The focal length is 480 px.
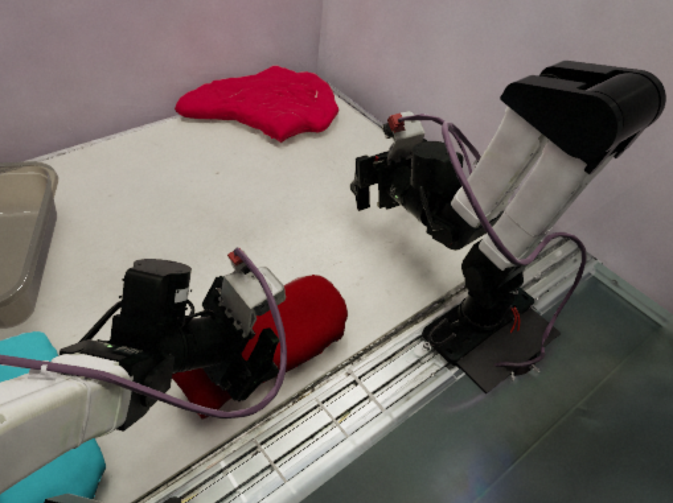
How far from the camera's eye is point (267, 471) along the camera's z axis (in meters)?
0.600

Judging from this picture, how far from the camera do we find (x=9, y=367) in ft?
1.943

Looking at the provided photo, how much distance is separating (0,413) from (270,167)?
0.792m

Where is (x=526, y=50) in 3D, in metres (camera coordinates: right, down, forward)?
(0.330, -0.349, 0.869)

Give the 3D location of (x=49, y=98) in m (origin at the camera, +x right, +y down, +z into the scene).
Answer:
(-0.576, -0.307, 0.954)

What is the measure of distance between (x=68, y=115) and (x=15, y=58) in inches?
5.67

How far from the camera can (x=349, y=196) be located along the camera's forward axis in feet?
3.162

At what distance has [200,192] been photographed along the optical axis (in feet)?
3.049

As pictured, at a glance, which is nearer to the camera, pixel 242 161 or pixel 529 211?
pixel 529 211

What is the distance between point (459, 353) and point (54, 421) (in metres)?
0.563

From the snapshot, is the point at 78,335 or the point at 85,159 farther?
the point at 85,159

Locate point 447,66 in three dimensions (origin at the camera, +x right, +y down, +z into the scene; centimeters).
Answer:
(22.6, -37.7, 101.3)

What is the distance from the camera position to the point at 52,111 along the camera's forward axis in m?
0.973

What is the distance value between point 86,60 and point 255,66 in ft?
1.336

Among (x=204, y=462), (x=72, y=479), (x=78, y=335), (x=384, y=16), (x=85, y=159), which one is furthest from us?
(x=384, y=16)

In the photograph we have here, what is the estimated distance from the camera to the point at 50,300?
0.728 metres

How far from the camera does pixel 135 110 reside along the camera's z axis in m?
1.088

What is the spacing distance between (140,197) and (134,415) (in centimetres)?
59.4

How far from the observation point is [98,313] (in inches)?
28.38

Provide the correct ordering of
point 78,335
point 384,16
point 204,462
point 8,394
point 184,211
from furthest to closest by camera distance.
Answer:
point 384,16 → point 184,211 → point 78,335 → point 204,462 → point 8,394

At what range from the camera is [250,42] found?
117.2cm

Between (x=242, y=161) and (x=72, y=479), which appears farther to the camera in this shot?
(x=242, y=161)

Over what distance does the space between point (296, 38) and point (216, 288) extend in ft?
2.961
